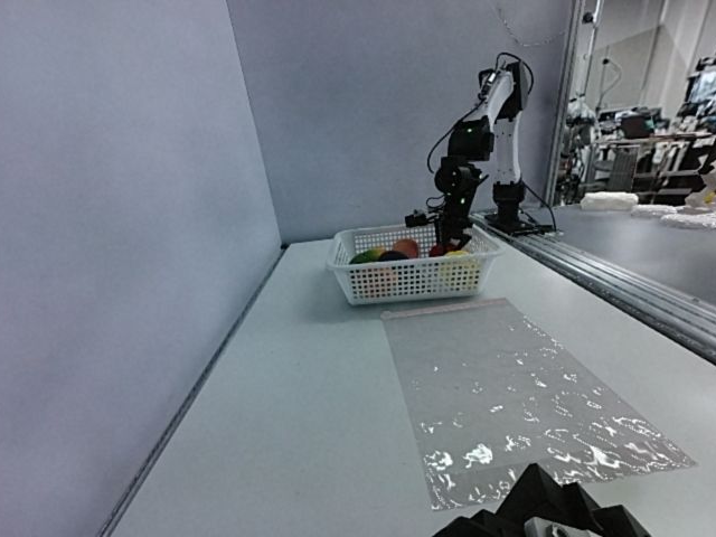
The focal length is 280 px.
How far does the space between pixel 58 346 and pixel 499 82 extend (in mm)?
850

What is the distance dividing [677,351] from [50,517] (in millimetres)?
725

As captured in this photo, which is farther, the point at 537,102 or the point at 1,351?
the point at 537,102

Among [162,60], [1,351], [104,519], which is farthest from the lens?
[162,60]

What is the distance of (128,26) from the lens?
40.8 centimetres

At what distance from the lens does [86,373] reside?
288mm

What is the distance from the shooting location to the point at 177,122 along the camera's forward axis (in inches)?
19.64

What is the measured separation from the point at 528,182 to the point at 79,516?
1352mm

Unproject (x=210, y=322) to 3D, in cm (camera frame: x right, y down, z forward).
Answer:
(-27.3, 10.2, 52.4)

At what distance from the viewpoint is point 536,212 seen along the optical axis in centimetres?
105.6

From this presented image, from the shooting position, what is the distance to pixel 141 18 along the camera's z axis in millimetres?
439

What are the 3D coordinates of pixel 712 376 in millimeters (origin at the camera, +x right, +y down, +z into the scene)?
(439, 134, 336)

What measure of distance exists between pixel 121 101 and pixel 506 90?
0.728 metres

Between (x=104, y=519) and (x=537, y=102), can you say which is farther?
(x=537, y=102)

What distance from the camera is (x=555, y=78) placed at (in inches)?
37.03

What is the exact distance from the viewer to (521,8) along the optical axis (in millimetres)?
862

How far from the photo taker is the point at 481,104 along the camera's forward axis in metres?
0.599

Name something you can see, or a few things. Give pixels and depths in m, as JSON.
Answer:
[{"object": "white plastic basket", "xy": [345, 243], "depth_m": 0.744}, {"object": "crumpled wrapping", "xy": [672, 219], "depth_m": 0.767}, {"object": "clear zip-top bag", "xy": [524, 403], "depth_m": 0.330}]
